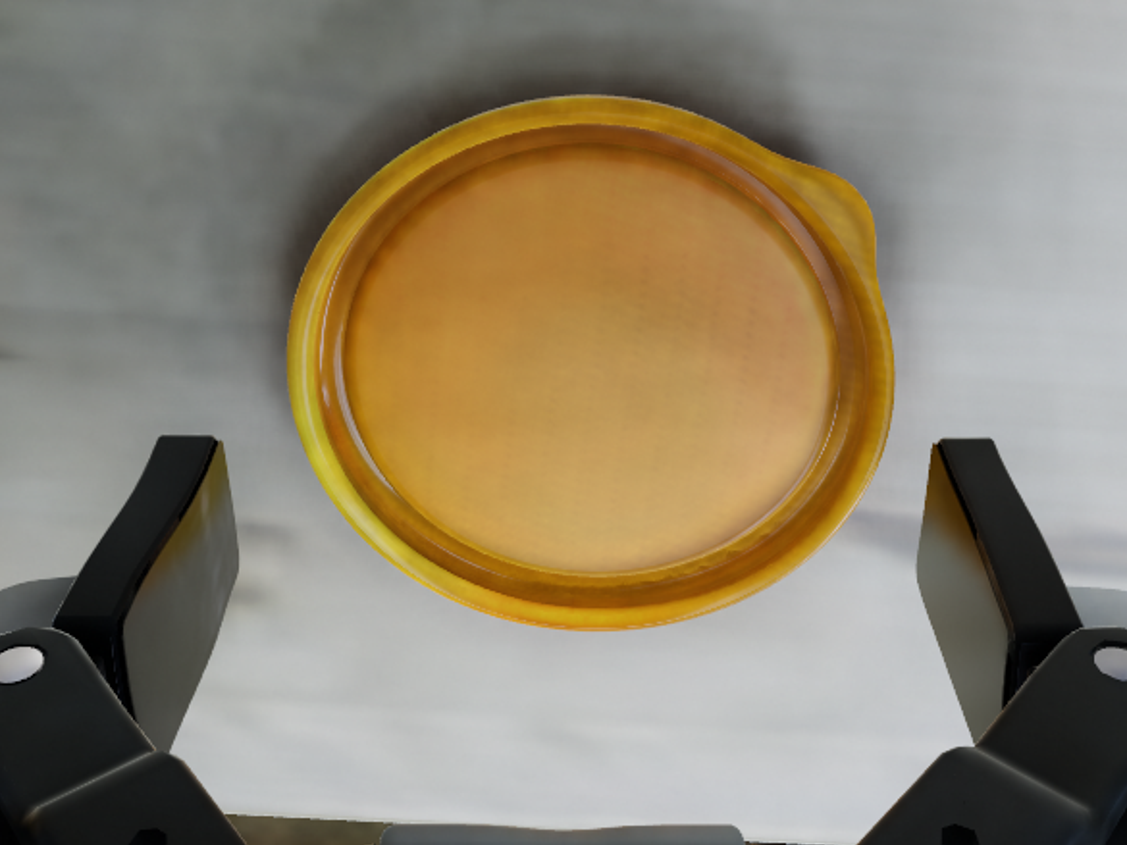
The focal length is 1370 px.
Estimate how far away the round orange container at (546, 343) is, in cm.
17.9
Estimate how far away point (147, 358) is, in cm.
18.5
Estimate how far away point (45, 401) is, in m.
0.19
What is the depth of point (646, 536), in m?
0.19
